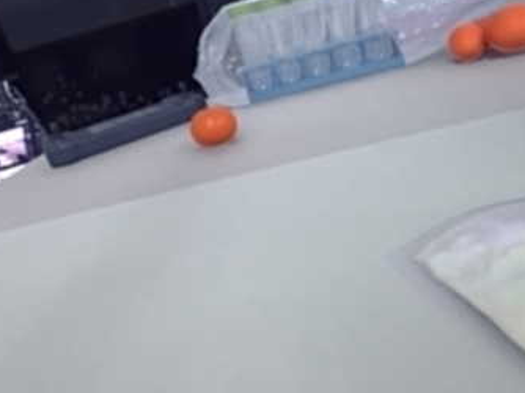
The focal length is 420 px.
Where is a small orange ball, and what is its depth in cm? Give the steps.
Position in the image: (219, 121)
Edges: (190, 126), (237, 126)
Apparent span = 237 − 190 = 47 px
True span ≈ 4.2 cm
Distance from the camera = focal length × true span / apparent span = 420 × 4.2 / 47 = 37.5 cm
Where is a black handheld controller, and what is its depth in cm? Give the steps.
Position in the image: (71, 153)
Edges: (42, 151), (204, 97)
Apparent span = √((204 − 42)² + (151 − 97)²) = 171 px
True span ≈ 20.5 cm
Distance from the camera = focal length × true span / apparent span = 420 × 20.5 / 171 = 50.4 cm
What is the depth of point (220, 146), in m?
0.385
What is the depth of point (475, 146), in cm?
23.6
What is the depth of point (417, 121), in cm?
30.3
